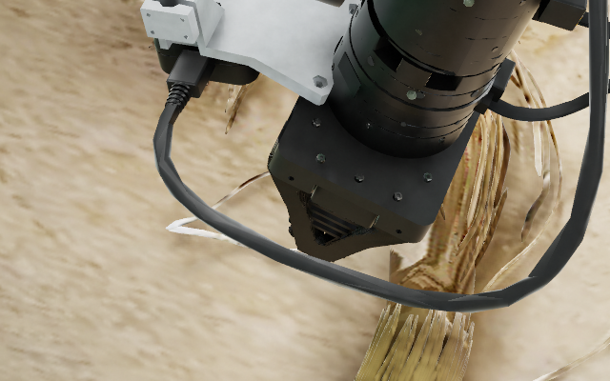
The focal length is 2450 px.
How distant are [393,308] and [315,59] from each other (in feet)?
0.414

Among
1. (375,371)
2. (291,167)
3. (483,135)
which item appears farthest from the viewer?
(483,135)

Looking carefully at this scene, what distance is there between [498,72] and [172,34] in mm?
123

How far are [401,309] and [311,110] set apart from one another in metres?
0.113

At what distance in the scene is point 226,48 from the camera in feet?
3.040

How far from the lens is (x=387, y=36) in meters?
0.883

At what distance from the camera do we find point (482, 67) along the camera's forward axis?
0.883m

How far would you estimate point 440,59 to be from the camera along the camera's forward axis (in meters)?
0.875

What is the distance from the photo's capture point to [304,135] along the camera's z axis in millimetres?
919

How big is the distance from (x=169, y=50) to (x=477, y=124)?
0.578 ft

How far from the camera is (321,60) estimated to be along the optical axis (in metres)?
0.929

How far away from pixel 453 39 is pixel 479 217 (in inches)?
6.91

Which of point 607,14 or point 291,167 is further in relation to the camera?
point 291,167

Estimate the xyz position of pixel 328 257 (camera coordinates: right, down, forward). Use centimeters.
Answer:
(1.0, 2.8, 100.6)

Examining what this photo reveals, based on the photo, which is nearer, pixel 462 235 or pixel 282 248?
pixel 282 248

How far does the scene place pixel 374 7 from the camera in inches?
34.89

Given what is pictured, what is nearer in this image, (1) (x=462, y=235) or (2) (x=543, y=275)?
(2) (x=543, y=275)

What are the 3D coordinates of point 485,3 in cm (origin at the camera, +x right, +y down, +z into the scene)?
(6.2, -6.5, 84.8)

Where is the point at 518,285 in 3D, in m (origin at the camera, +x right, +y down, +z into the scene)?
(0.071, 0.031, 0.813)

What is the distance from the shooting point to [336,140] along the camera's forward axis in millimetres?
922

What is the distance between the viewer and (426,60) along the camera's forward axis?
87.8cm

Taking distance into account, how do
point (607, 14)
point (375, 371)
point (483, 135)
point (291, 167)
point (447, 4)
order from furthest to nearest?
point (483, 135) > point (375, 371) > point (291, 167) > point (447, 4) > point (607, 14)

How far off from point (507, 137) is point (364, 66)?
184 millimetres
